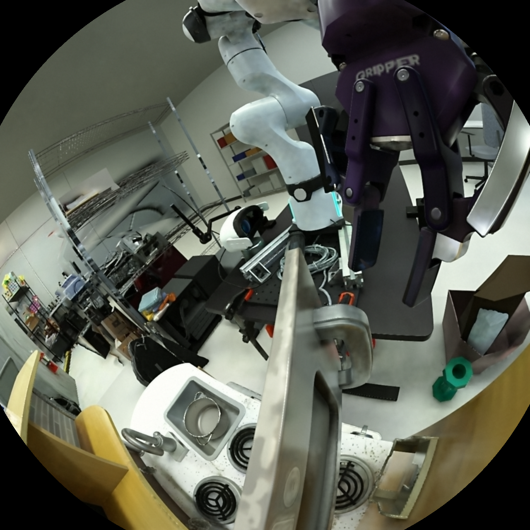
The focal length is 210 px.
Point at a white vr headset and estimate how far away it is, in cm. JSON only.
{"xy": [243, 220], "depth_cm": 69.8}
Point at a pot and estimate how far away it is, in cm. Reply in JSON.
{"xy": [207, 413], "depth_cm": 50.4}
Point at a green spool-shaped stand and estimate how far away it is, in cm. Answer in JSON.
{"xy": [445, 386], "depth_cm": 52.1}
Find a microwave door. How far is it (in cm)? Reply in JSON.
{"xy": [283, 454], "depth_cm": 4.2}
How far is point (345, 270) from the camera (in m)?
0.400
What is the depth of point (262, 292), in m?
0.528
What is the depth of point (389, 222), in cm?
54.3
